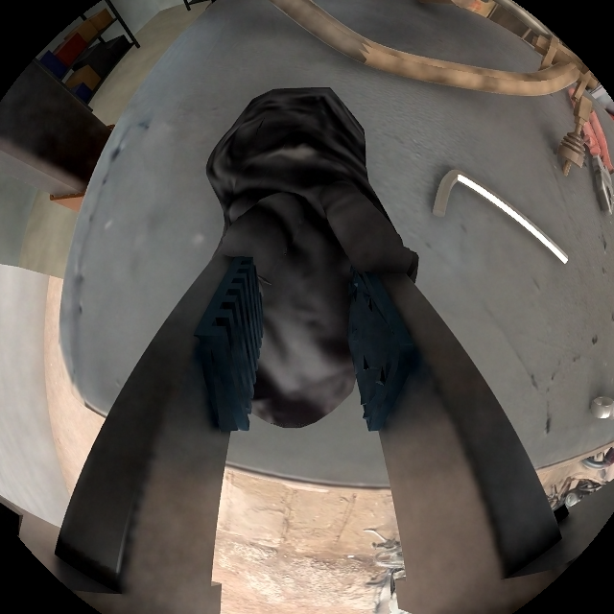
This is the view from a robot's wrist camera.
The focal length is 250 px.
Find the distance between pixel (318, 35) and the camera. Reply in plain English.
Pixel (318, 35) is at a depth of 10.0 cm.
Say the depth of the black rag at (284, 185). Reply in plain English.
The z-distance from the camera to the black rag at (284, 185) is 6.0 cm.
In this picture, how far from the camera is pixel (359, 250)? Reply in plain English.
Seen from the camera, pixel (359, 250) lies at a depth of 4.5 cm.
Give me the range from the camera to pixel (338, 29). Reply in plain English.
Pixel (338, 29) has a depth from the camera of 9.3 cm.
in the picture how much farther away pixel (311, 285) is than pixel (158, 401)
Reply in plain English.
The front-to-back separation from pixel (158, 401) back to pixel (311, 285) is 4.2 cm.
